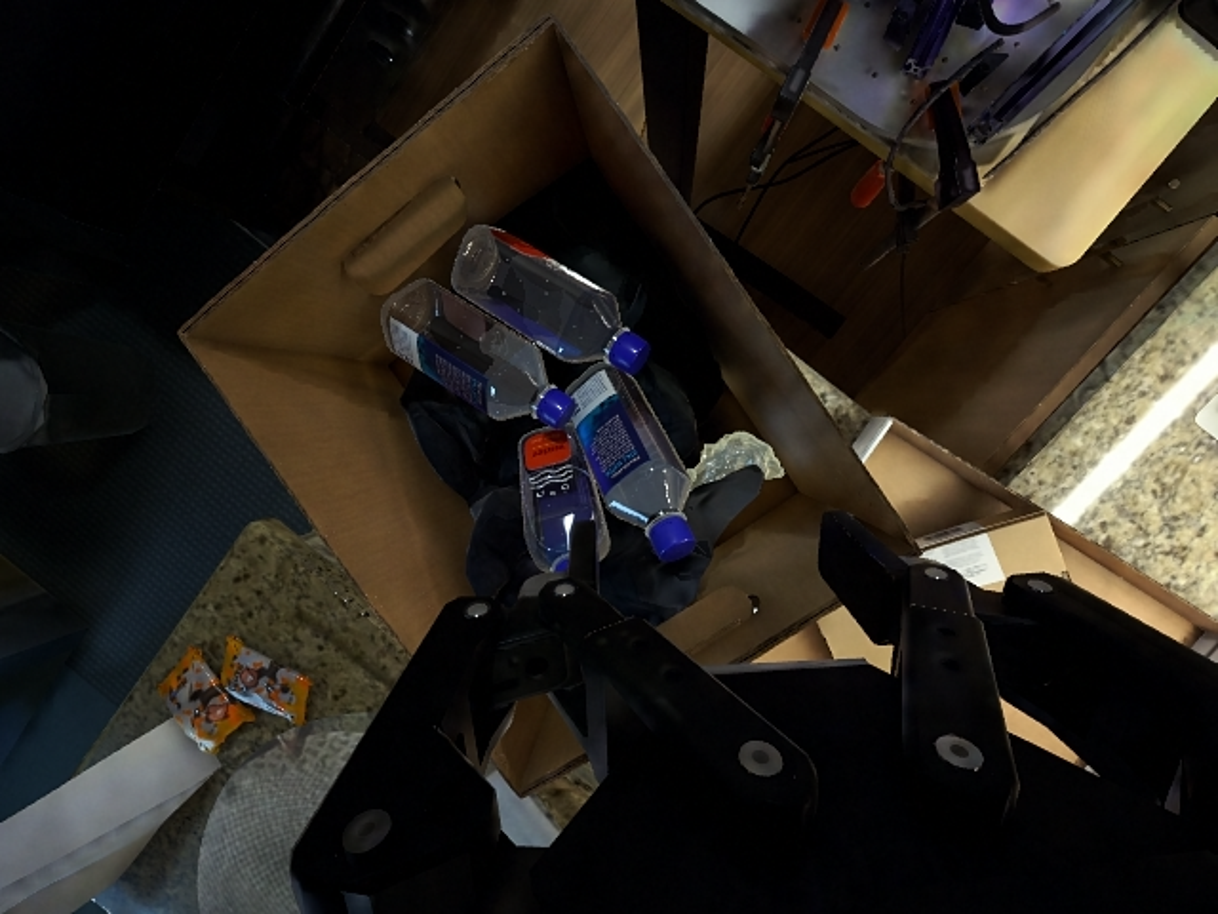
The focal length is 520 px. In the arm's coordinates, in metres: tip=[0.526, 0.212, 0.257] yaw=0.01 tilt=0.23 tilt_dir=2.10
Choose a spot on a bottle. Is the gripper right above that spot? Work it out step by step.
Bottle: at (499, 278)
Going straight down, the gripper lands at: (679, 453)
Gap right in the picture ≈ -0.141 m
Gap up in the picture ≈ 0.148 m
Picture right, in the arm's axes = (cos(yaw), sin(yaw)) = (cos(0.01), sin(0.01)) = (1.000, 0.010)
Picture up, in the arm's axes = (-sin(yaw), cos(yaw)) = (-0.010, 1.000)
Move = gap right × picture right + gap up × picture up = -0.141 × (1.000, 0.010) + 0.148 × (-0.010, 1.000) = (-0.142, 0.147) m
Target = tip + move = (0.526, 0.212) + (-0.142, 0.147) = (0.384, 0.359) m
Distance to move = √((-0.142)² + 0.147²) = 0.204 m
Lined up (within 0.02 m)? 0.204 ≥ 0.02, so no
